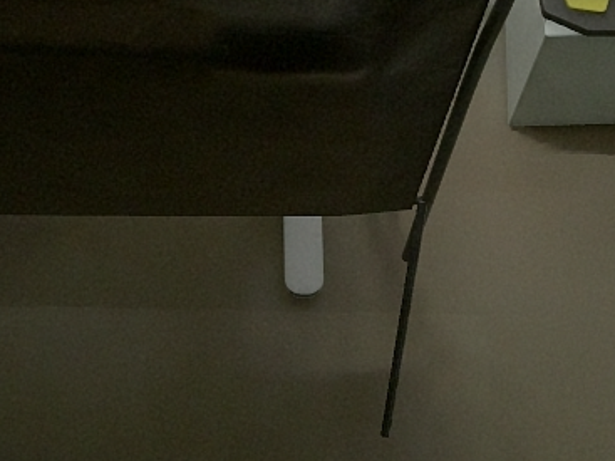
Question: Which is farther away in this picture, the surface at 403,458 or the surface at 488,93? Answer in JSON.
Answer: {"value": "surface at 488,93"}

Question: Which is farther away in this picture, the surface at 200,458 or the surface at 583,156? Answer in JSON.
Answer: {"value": "surface at 583,156"}

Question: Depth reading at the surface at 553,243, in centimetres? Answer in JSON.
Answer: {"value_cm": 209}

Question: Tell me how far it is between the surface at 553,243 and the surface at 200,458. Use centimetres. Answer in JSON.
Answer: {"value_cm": 78}

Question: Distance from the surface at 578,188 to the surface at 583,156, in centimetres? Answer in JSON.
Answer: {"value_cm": 7}

